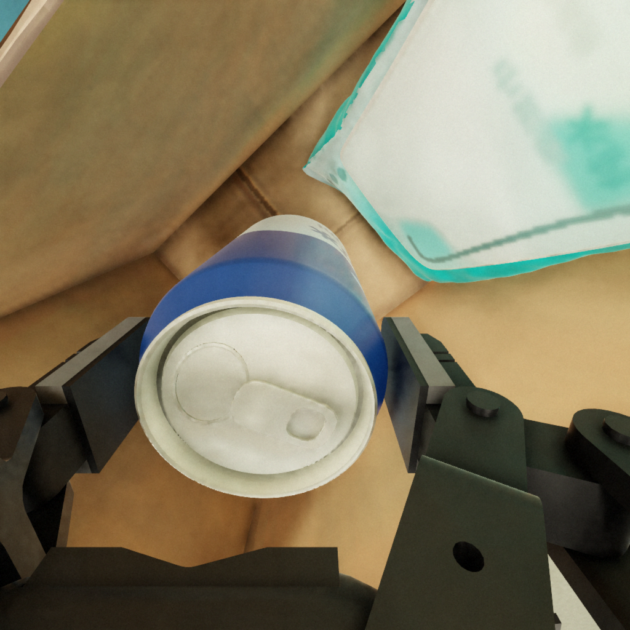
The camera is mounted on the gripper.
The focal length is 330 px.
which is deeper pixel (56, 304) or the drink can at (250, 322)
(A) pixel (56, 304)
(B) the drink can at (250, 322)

(A) pixel (56, 304)

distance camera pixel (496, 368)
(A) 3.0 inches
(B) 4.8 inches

(B) 4.8 inches

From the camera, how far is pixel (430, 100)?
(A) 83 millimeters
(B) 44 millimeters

(A) 83 millimeters

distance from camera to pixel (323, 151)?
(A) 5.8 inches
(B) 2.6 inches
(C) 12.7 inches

(A) 5.8 inches

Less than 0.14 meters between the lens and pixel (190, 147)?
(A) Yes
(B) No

(A) Yes

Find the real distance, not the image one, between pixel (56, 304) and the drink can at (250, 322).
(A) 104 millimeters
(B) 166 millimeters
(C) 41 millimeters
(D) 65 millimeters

(A) 104 millimeters

